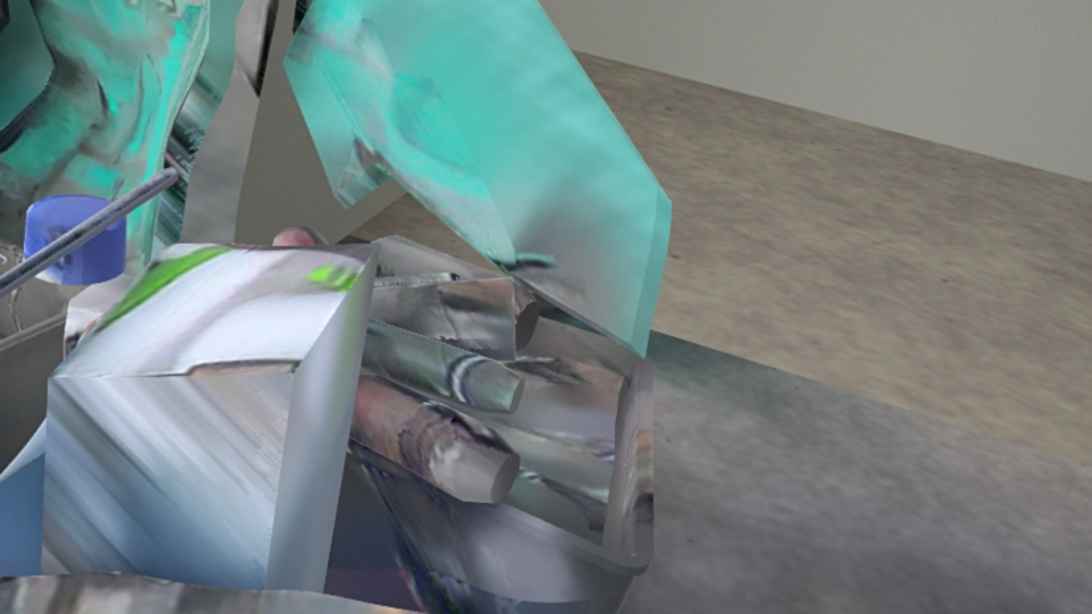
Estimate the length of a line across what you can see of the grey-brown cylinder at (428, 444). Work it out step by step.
Actual size: about 3.5 cm
Edges: (415, 472), (448, 406)
Apparent size = sqrt((448 - 415)^2 + (472 - 406)^2) = 74 px
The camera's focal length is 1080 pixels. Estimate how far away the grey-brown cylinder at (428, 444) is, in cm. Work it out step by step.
Depth = focal length * actual size / apparent size = 1080 * 3.5 / 74 = 51.1 cm
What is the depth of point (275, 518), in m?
0.35
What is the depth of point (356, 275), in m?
0.40
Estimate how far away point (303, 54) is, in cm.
71.1
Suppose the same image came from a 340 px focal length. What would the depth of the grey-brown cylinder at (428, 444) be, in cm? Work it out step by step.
Depth = focal length * actual size / apparent size = 340 * 3.5 / 74 = 16.1 cm
